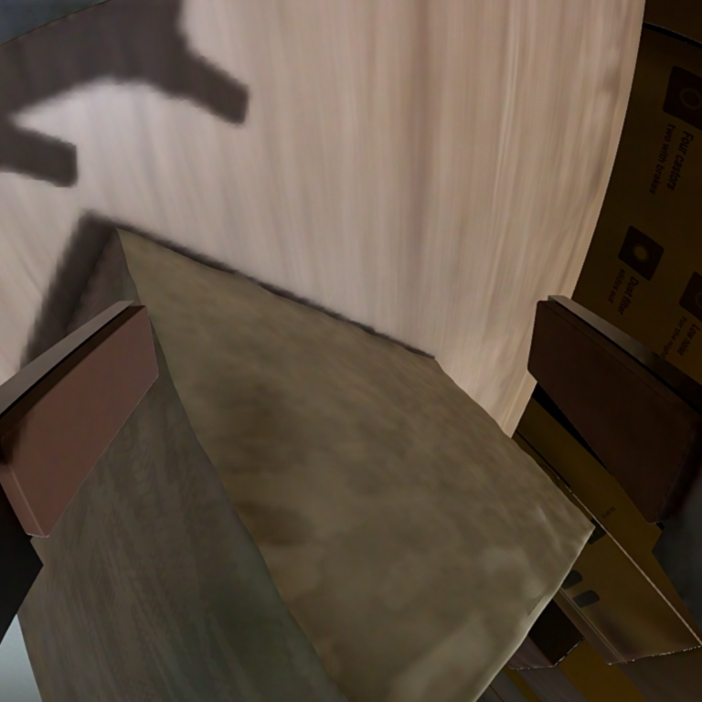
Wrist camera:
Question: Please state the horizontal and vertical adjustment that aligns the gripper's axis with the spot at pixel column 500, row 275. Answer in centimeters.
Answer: right 13.9 cm, then down 5.1 cm

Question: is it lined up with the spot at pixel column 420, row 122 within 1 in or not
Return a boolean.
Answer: false

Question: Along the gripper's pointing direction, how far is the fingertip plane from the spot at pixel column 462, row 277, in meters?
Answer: 0.240 m

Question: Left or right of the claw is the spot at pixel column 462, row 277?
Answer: right

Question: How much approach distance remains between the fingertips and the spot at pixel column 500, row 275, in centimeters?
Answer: 27.0 cm

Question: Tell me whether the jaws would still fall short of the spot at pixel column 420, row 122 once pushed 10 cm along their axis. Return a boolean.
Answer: true

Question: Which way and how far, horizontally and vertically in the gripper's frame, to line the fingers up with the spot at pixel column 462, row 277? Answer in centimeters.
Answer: right 9.6 cm, then down 4.6 cm

